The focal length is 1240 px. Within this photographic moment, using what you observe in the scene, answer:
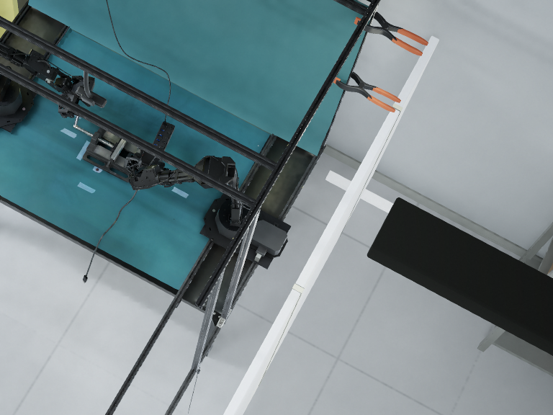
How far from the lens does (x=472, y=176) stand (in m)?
4.931

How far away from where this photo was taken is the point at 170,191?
4.395 m

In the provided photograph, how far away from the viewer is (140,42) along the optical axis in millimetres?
4460

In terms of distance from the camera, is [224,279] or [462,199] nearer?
[224,279]

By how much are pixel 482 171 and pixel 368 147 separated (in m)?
0.519

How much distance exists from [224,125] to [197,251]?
1.656 ft

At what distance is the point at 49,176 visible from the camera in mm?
4357

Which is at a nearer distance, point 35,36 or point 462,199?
point 35,36

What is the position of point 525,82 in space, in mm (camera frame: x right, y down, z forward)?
(850, -427, 4241)

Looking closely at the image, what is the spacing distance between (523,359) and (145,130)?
1793mm

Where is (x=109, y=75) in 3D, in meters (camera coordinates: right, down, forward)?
(-0.458, -0.362, 3.396)

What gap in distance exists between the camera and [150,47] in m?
4.460

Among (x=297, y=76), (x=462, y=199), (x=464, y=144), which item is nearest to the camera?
(x=297, y=76)

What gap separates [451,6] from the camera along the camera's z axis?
408.5 cm

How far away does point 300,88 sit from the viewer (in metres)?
4.193

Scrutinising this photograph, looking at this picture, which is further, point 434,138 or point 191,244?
point 434,138

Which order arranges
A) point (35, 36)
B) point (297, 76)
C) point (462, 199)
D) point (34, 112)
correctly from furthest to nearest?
point (462, 199), point (34, 112), point (297, 76), point (35, 36)

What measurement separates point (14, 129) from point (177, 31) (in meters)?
0.691

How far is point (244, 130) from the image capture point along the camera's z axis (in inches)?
178.11

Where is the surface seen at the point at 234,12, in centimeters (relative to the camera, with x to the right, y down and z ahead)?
(-13.5, -62.6, 398.9)

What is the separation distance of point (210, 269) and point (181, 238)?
0.150 metres

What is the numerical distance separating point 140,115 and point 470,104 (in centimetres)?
119.9

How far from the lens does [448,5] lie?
160.98 inches
